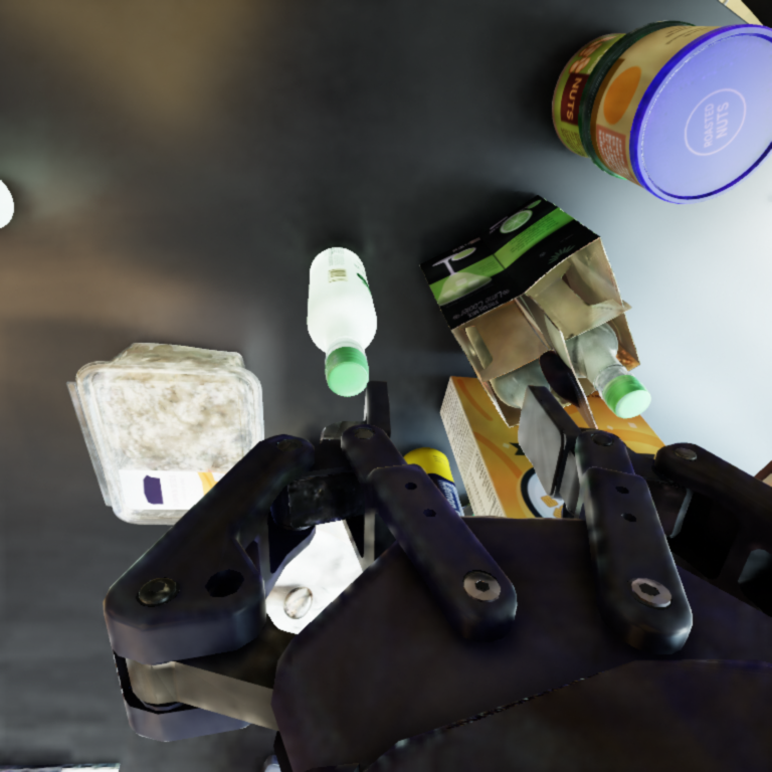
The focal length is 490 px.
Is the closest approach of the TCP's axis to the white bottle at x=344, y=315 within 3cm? No
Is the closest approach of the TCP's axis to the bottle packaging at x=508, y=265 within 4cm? No
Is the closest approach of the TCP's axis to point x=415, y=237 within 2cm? No
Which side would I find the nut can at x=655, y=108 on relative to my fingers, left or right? Right
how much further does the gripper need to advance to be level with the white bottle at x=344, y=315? Roughly 15.7cm
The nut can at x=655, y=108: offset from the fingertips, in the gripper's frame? 12.1cm right, then 11.0cm up, then 13.7cm forward
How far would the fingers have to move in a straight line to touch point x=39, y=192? Roughly 36.7cm
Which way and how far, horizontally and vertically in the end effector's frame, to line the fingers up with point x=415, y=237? 0.5cm right, then 3.1cm up
